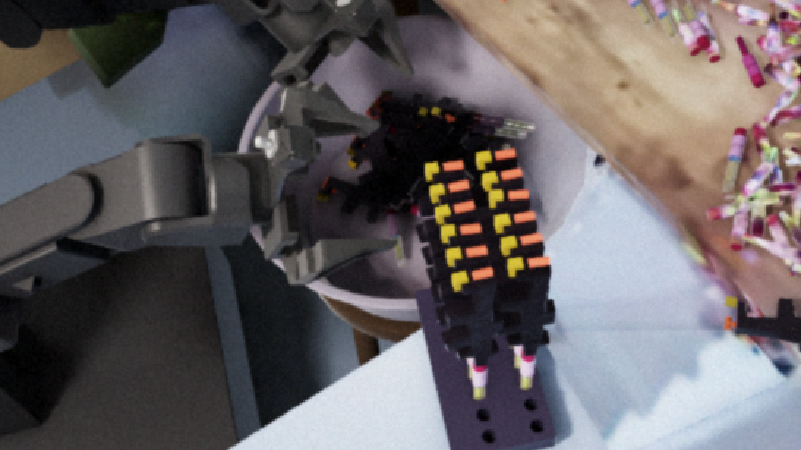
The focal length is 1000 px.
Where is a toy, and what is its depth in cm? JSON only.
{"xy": [456, 110], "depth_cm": 103.7}
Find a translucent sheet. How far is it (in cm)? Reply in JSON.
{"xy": [628, 381], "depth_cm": 77.7}
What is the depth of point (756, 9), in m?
0.92
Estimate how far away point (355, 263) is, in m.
1.03
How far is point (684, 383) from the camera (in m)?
0.77
